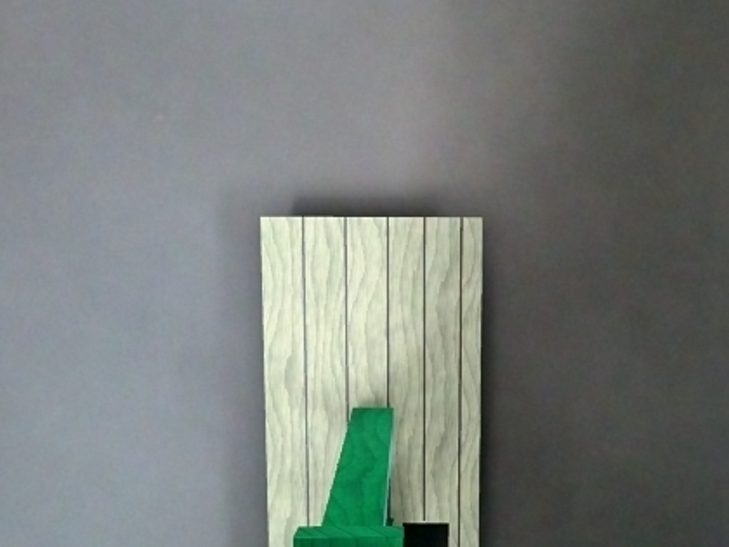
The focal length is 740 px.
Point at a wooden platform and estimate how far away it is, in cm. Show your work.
Position in the image: (351, 349)
Edges: (267, 464), (478, 464)
Size in the image = 478 - 267 = 211 px
Actual size ≈ 8.3 cm
Depth = focal length · actual size / size in the image = 740 · 8.3 / 211 = 29.1 cm
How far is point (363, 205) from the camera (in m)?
0.30
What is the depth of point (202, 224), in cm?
30.5
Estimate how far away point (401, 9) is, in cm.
29.5
